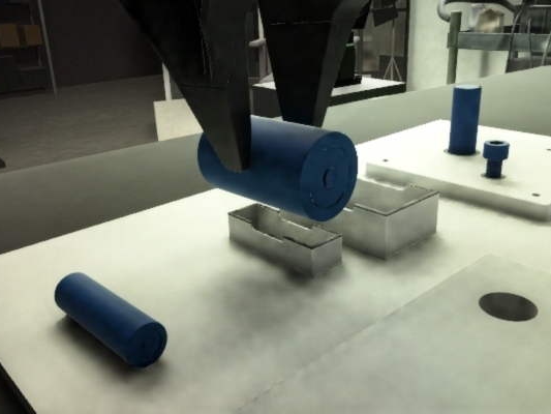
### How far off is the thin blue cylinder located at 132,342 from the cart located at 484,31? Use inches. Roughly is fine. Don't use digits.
sixty-three inches

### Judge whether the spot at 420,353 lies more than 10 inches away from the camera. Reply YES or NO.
NO

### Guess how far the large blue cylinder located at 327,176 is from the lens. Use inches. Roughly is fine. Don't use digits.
eight inches

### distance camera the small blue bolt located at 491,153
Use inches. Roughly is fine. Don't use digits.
twelve inches

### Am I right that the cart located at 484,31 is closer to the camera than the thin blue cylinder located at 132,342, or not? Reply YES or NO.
NO

